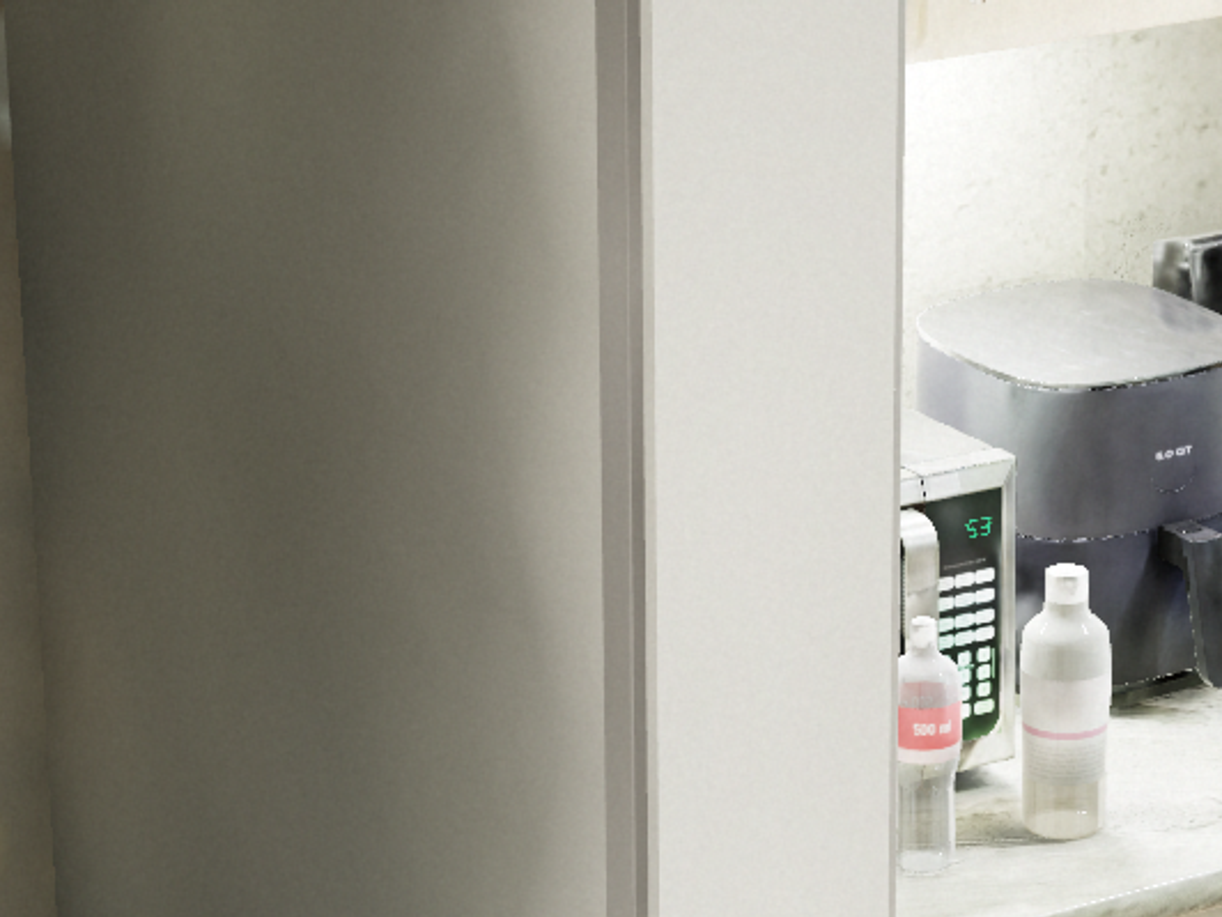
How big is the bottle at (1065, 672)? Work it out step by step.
True size ≈ 21.9 cm
Edge pixels: (1065, 565), (1065, 838)
Apparent size = 838 - 565 = 273 px
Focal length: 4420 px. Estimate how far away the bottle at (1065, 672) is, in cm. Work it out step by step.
Depth = focal length · true size / apparent size = 4420 · 21.9 / 273 = 354.6 cm
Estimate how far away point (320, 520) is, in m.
3.02
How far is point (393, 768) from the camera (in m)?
2.98
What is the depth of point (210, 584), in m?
3.23
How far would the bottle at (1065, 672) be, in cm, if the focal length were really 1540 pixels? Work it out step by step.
Depth = focal length · true size / apparent size = 1540 · 21.9 / 273 = 123.5 cm
